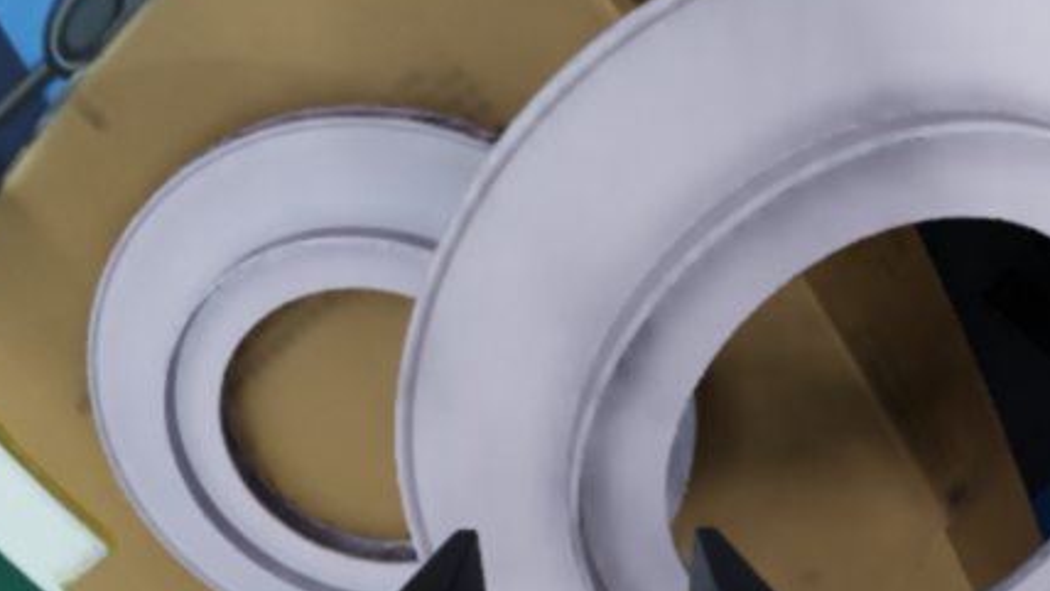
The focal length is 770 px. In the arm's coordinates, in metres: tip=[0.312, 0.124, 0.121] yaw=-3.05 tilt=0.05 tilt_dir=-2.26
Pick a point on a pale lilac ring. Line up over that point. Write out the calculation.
Pale lilac ring: at (366, 217)
Spot straight below the gripper: (581, 455)
Offset right in the image ≈ -0.054 m
Offset up in the image ≈ 0.020 m
Image right, in the arm's axes = (cos(yaw), sin(yaw)) = (cos(-3.05), sin(-3.05)) = (-0.996, -0.091)
Image up, in the arm's axes = (-sin(yaw), cos(yaw)) = (0.091, -0.996)
Move = offset right · image right + offset up · image up = -0.054 · (-0.996, -0.091) + 0.020 · (0.091, -0.996) = (0.056, -0.015) m
Goal = tip + move = (0.312, 0.124) + (0.056, -0.015) = (0.368, 0.109) m
Length of the move = √(0.056² + (-0.015)²) = 0.058 m
Lined up already (within 0.02 m)? 0.058 ≥ 0.02, so no
